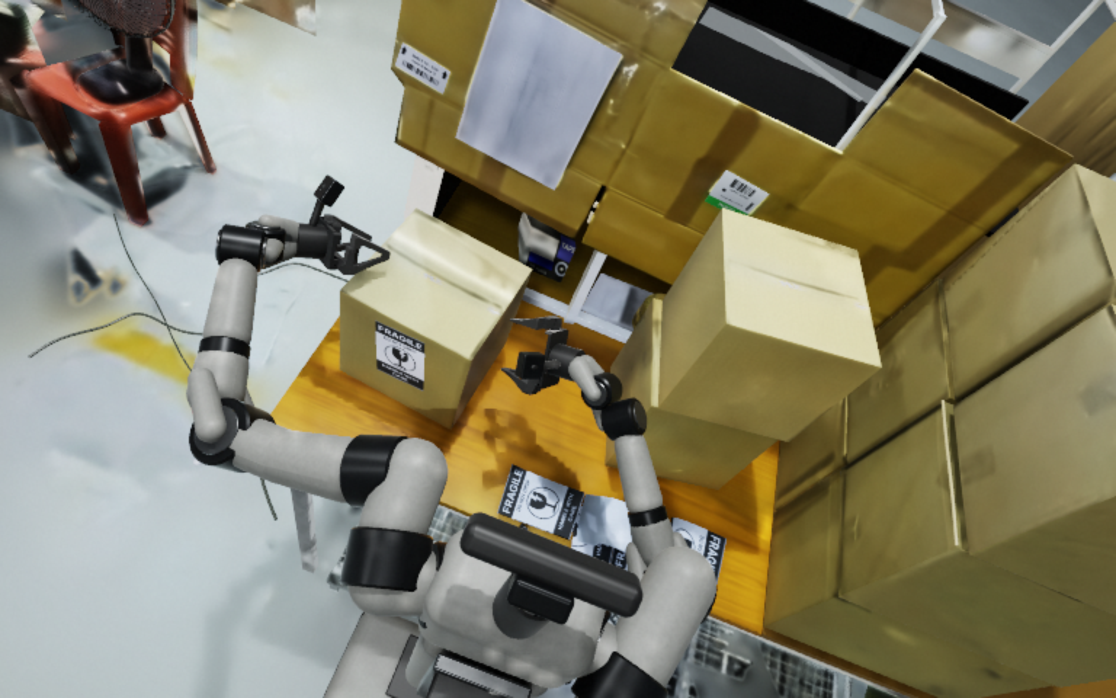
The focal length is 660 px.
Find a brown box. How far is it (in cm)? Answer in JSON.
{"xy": [404, 346], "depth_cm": 114.9}
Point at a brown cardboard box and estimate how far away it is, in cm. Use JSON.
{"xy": [722, 358], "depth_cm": 101.1}
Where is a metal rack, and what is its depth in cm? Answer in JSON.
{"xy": [983, 39], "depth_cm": 125.9}
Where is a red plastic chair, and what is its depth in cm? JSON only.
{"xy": [31, 87], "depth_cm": 218.2}
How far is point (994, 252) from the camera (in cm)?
103.3
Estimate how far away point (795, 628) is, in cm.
121.2
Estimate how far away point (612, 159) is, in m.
1.155
